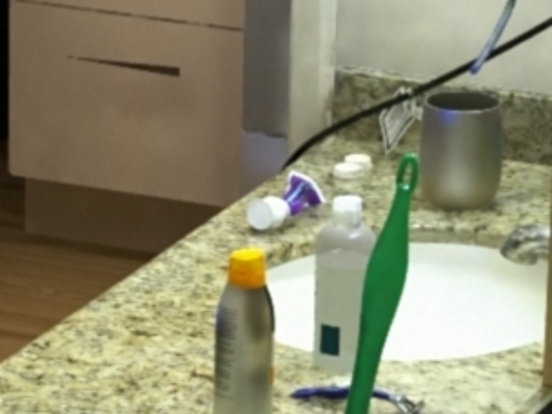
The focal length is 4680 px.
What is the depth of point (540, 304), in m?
4.739
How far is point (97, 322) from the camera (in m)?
4.459
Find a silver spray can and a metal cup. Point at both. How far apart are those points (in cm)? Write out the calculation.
Silver spray can: pixel (238, 325), depth ≈ 403.9 cm
Metal cup: pixel (471, 160), depth ≈ 476.9 cm
Difference in the image plane ≈ 30.8 cm
Depth difference = 476.9 - 403.9 = 73.0 cm
Straight-line distance = √(difference in the image plane² + depth difference²) = √(30.8² + 73.0²) = 79.2 cm
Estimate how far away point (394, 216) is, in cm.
370.4
